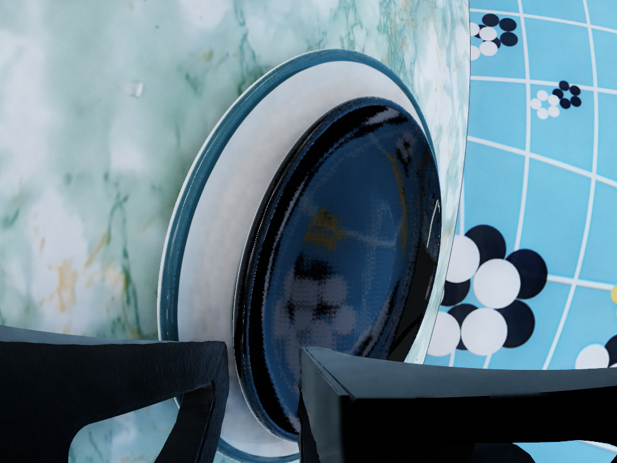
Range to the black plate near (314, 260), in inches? 4.6 in.
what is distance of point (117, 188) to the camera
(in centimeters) 6.9 cm.
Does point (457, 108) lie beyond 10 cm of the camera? Yes.
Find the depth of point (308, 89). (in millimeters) 95 mm.
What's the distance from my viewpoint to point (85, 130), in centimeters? 6.0 cm.
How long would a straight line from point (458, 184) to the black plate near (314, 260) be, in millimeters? 236 mm.
